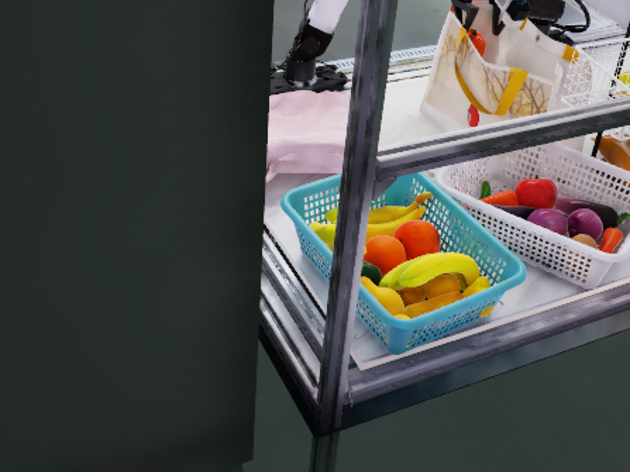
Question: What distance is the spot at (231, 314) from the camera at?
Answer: 1.14 m

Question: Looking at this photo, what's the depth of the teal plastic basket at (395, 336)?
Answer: 1.36 m

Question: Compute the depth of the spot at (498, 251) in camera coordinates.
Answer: 1.46 m

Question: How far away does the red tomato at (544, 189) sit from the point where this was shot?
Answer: 1.64 m

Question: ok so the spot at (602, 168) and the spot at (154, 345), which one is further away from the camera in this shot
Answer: the spot at (602, 168)

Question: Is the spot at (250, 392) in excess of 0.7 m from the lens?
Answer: yep

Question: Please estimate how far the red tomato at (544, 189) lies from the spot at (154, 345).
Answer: 0.82 m

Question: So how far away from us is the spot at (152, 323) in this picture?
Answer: 1.09 m

